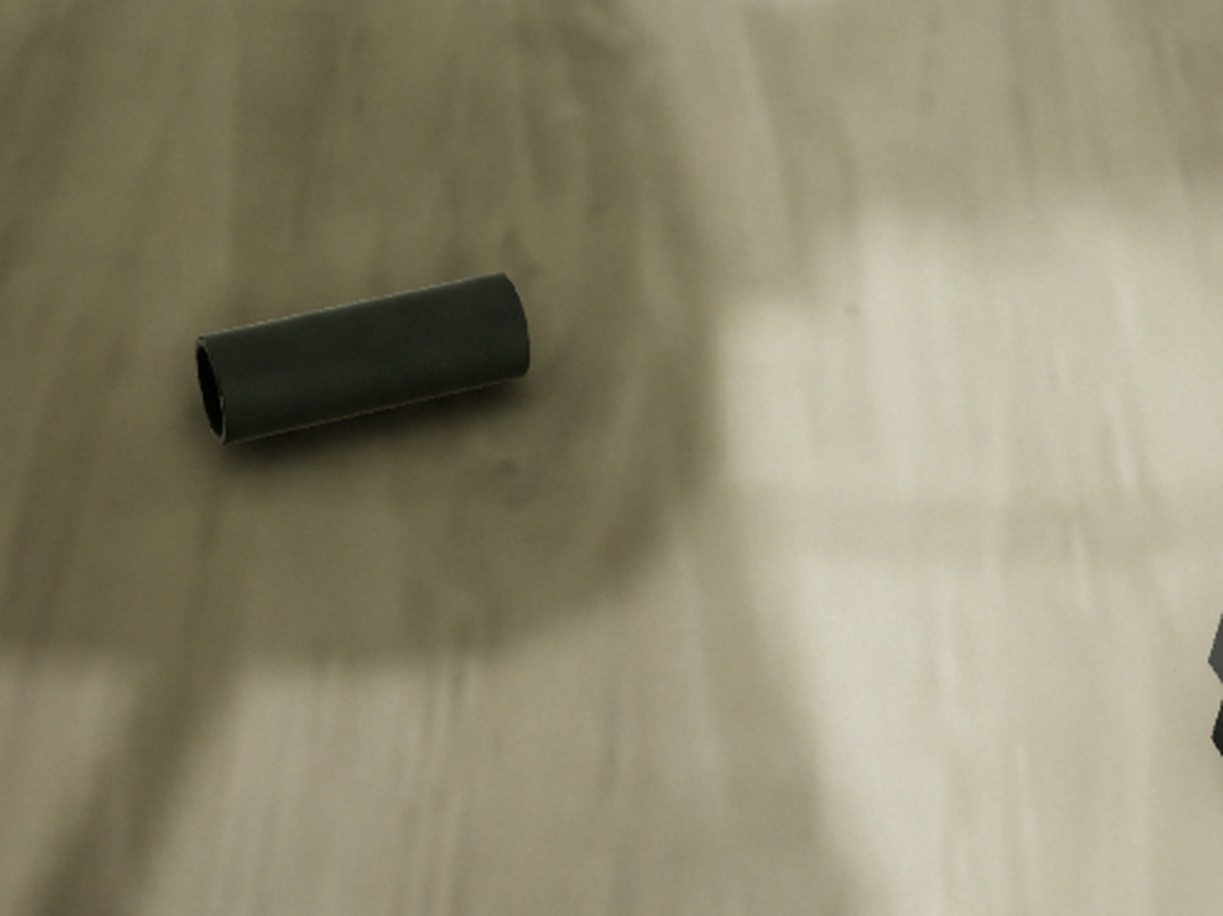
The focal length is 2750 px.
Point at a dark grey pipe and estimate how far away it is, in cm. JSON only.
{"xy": [241, 370], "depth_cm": 50.5}
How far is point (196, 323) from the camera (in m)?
0.544
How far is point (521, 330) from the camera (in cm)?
52.2
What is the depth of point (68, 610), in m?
0.484
